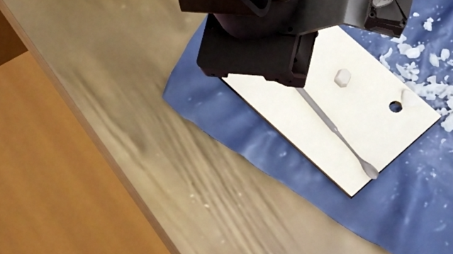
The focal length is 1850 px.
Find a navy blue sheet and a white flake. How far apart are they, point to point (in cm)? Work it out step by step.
Navy blue sheet: at (411, 207), depth ~ 138.8 cm
White flake: at (403, 47), depth ~ 145.6 cm
Difference across the image ~ 11.9 cm
Depth difference = 145.6 - 138.8 = 6.8 cm
Total distance = sqrt(difference across the image**2 + depth difference**2) = sqrt(11.9**2 + 6.8**2) = 13.7 cm
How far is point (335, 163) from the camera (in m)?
1.401
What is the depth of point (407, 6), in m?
1.182
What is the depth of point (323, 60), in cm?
144.6
